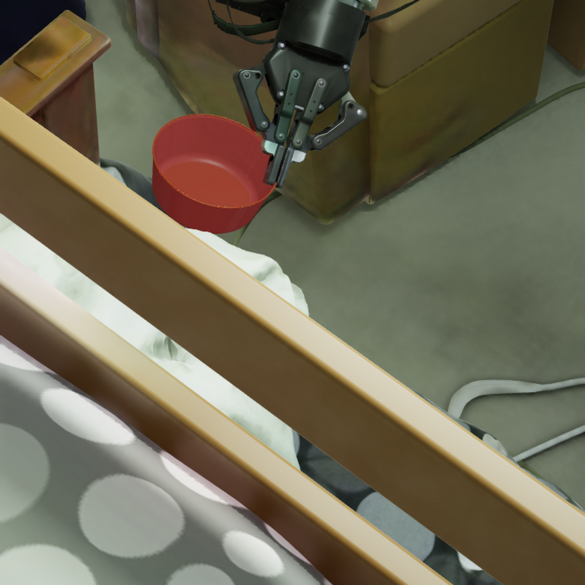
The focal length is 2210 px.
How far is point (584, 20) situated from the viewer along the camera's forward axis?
3.324 metres

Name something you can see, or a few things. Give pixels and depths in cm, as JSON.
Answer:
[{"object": "white hanger", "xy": [489, 388], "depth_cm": 312.9}]

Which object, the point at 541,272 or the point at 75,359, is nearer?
the point at 75,359

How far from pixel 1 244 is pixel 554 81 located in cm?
180.4

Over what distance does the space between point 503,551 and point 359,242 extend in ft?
7.407

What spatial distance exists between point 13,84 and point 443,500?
51.12 inches

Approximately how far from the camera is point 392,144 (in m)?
3.172

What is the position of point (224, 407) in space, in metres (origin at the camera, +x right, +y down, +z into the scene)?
(-0.056, 0.094, 1.801)

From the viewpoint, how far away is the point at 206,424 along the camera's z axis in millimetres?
1183

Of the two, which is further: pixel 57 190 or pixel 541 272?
pixel 541 272

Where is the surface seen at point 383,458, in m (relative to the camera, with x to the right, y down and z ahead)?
(0.043, 0.079, 1.048)

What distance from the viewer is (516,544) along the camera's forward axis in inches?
39.93

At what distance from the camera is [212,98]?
3262 mm

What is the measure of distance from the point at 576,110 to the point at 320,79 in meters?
1.479

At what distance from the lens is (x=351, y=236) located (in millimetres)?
3282

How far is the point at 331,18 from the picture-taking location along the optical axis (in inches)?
78.39

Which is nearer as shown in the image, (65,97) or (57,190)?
(57,190)

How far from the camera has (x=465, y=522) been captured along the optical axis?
1.034 m
